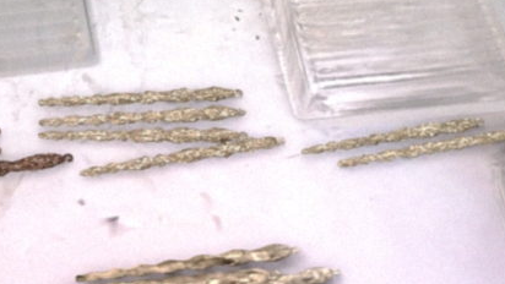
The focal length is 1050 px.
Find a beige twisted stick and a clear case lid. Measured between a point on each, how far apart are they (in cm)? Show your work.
Beige twisted stick: at (69, 102), depth ≈ 80.8 cm
Clear case lid: at (403, 41), depth ≈ 88.2 cm
Difference in the image plane ≈ 26.9 cm
Depth difference = 88.2 - 80.8 = 7.4 cm
Total distance = sqrt(difference in the image plane^2 + depth difference^2) = sqrt(26.9^2 + 7.4^2) = 27.9 cm
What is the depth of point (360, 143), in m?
0.832
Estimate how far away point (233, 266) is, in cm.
72.5
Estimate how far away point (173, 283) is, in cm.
70.6
